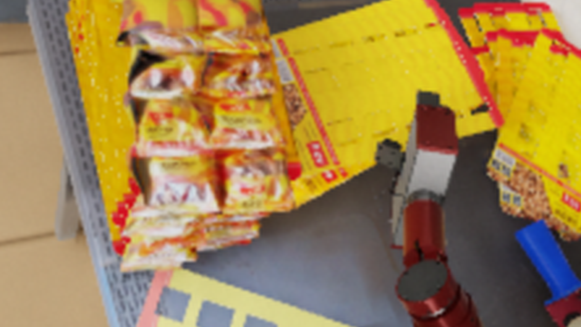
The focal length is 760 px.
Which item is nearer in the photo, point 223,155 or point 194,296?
point 223,155

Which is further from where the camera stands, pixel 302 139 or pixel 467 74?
pixel 467 74

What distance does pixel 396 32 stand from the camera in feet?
3.604

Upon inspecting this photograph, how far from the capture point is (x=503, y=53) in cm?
121.8

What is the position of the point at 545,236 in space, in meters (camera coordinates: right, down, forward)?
(0.348, 0.100, 1.038)

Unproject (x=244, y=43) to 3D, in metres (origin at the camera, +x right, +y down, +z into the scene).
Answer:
(-0.047, -0.124, 0.790)

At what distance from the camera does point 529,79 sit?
3.966 feet

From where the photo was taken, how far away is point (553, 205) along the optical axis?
3.648 feet

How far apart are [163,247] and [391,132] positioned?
0.344 m

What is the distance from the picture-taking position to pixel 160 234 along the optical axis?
30.83 inches

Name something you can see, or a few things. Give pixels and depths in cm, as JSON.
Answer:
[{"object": "packed card", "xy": [129, 202], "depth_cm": 78.0}, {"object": "filled display card", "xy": [202, 92], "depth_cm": 77.1}]

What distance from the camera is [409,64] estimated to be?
3.416 ft

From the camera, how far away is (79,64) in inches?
37.31

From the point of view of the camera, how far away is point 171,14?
77.6 centimetres

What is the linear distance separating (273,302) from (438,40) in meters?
0.441

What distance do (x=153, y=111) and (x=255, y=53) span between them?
0.408 feet

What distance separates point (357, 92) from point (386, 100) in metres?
0.041

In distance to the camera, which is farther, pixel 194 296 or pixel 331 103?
pixel 331 103
